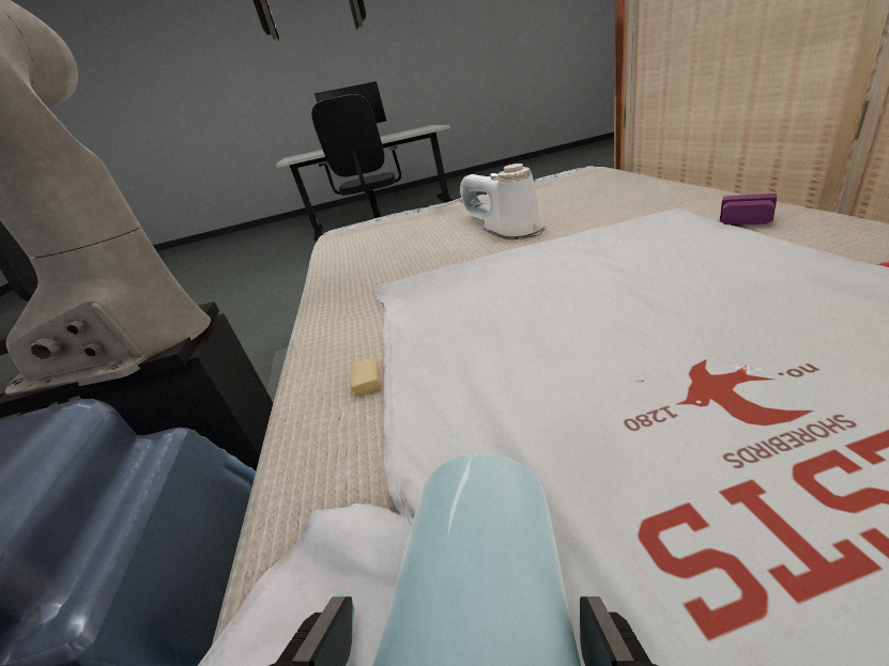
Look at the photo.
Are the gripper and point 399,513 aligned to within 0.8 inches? nope
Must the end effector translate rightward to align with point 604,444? yep
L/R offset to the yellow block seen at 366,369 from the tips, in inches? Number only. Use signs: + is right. -4
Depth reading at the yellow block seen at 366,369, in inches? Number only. 16
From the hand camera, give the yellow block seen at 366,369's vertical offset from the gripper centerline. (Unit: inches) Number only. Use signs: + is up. 4
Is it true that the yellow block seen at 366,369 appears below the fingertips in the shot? nope
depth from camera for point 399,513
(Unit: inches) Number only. 10
